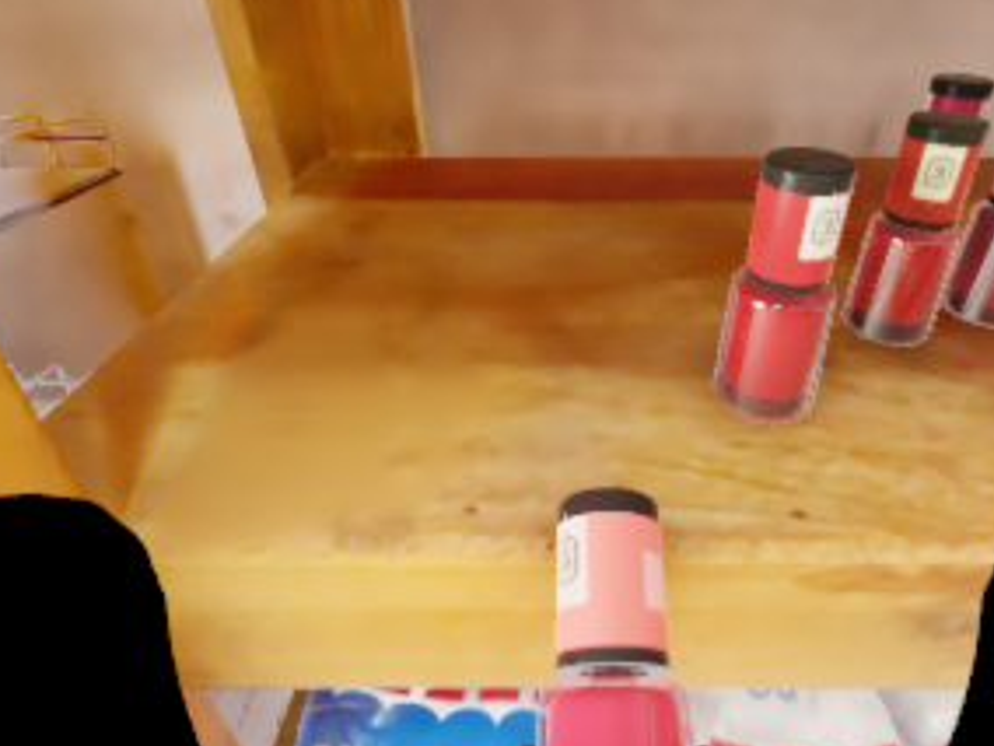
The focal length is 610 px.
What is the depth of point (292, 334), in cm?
21.6
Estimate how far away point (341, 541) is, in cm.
14.3
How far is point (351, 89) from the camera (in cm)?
38.7
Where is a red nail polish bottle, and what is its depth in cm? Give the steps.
Pixel: (796, 337)
Edges: (721, 337), (821, 357)
Apparent size = sqrt((821 - 721)**2 + (357 - 337)**2) = 102 px
Actual size ~ 2.7 cm
Depth = focal length * actual size / apparent size = 610 * 2.7 / 102 = 16.1 cm
